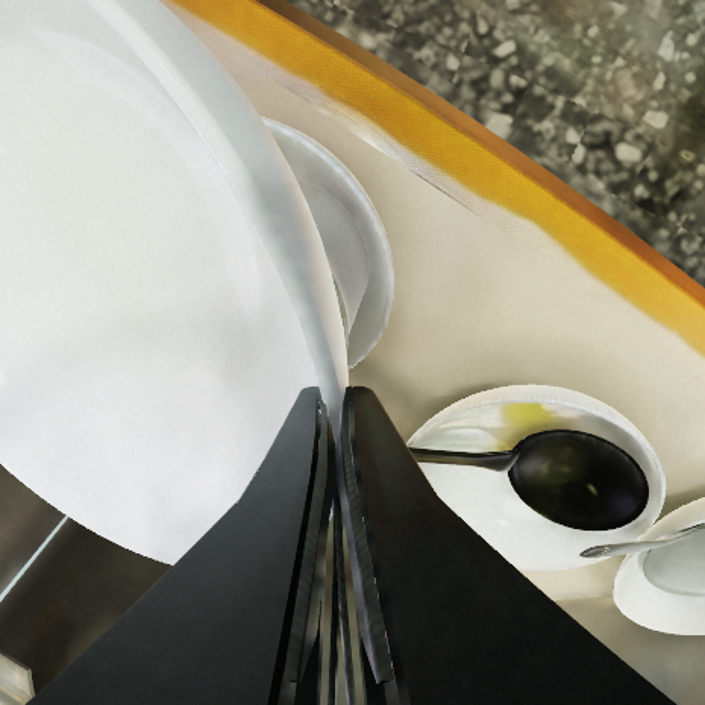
the black ladle at (581, 463) observed depth (centimeters):
40.1
camera-to-spot at pixel (648, 76) distance (centimeters):
76.6
which farther the spot at pixel (313, 472) or the spot at pixel (102, 282):
spot at pixel (102, 282)
the spot at pixel (357, 184)/the spot at pixel (56, 435) closer to camera:
spot at pixel (56, 435)
camera depth of the spot at pixel (241, 70) (centimeters):
31.9
the spot at pixel (482, 592) camera distance (centimeters):
5.0
